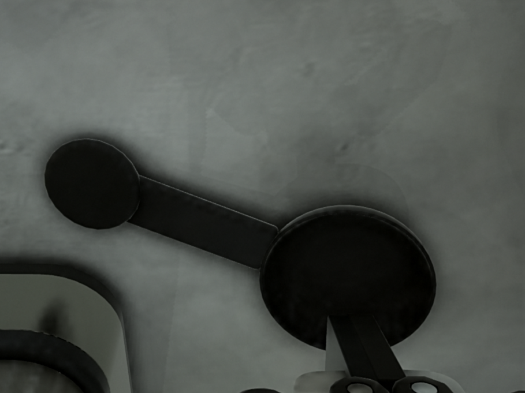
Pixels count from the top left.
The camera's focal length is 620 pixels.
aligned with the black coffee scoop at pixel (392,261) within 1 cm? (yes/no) no
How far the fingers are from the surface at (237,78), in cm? 7.8 cm
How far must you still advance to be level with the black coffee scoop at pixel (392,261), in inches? 1.2 in
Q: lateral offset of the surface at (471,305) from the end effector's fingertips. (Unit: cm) 5.0 cm right
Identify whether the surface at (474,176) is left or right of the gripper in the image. right
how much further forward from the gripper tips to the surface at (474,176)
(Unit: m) 0.027 m
